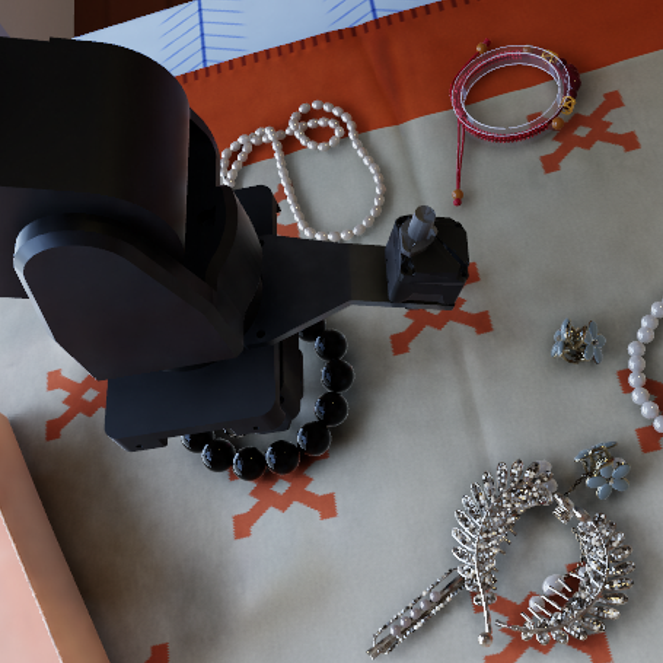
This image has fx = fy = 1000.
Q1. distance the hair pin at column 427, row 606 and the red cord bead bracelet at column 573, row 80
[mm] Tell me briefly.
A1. Just about 274 millimetres.

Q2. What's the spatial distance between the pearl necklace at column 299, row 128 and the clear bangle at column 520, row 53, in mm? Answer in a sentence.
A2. They're about 124 millimetres apart.

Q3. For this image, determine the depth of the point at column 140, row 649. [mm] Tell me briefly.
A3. Looks like 430 millimetres.

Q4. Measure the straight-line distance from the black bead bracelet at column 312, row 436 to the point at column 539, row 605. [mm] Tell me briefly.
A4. About 121 millimetres.

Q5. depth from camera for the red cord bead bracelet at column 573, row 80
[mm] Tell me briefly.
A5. Roughly 504 millimetres from the viewpoint.

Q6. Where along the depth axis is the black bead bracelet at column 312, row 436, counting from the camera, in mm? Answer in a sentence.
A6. It's roughly 438 millimetres from the lens.

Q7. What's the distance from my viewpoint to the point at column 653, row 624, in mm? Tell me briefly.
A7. Looks like 377 millimetres.

